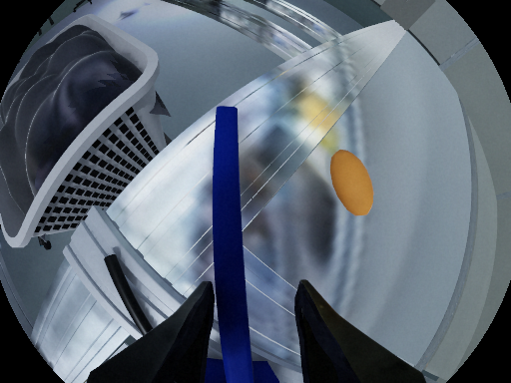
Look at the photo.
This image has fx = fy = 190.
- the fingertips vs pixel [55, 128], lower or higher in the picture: lower
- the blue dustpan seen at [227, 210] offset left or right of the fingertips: left 0.016m
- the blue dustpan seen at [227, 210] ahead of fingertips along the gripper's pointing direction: 0.034m
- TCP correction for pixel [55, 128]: left 0.228m and up 0.110m
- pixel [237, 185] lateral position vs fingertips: left 0.010m
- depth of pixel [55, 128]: 0.114m
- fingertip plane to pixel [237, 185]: 0.047m
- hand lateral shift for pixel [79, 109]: left 0.196m
